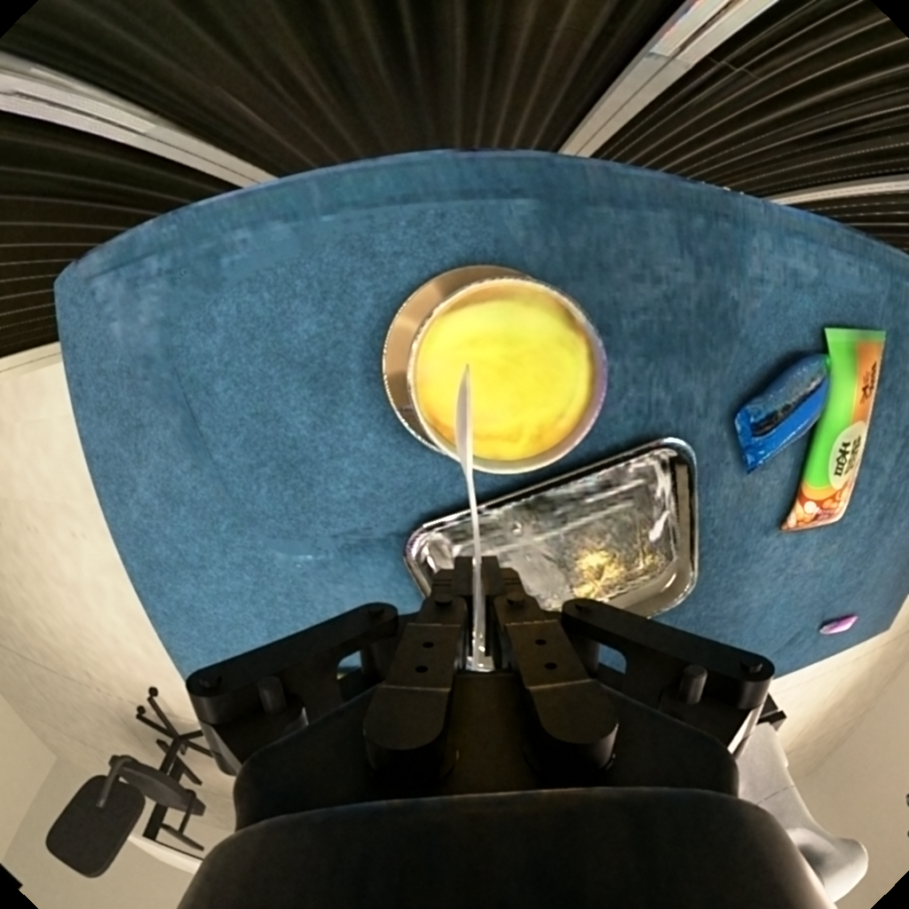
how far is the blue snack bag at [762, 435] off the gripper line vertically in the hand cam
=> 0.047 meters up
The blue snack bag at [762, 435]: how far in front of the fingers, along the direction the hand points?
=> 0.164 meters
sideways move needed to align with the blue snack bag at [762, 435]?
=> 0.256 meters to the right
